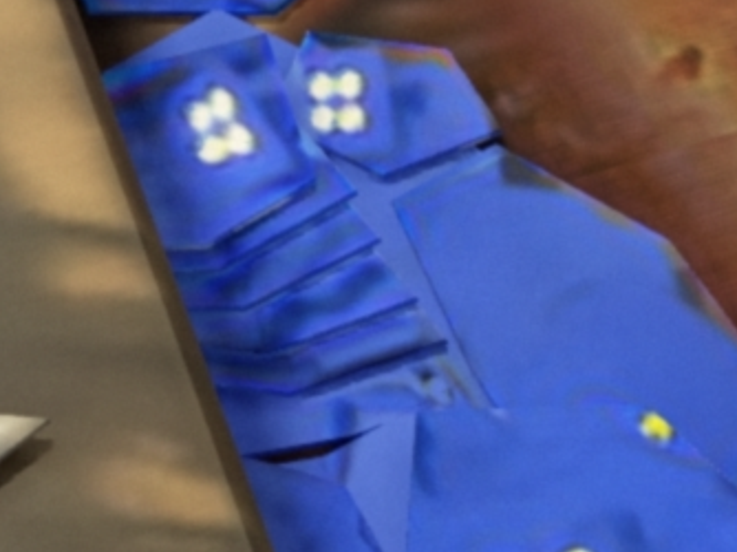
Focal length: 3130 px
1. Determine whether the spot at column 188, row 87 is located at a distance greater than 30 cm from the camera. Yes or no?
yes
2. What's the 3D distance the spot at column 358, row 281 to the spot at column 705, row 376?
6 cm
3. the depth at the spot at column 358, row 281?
53 cm
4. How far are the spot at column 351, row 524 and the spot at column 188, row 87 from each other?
9 cm
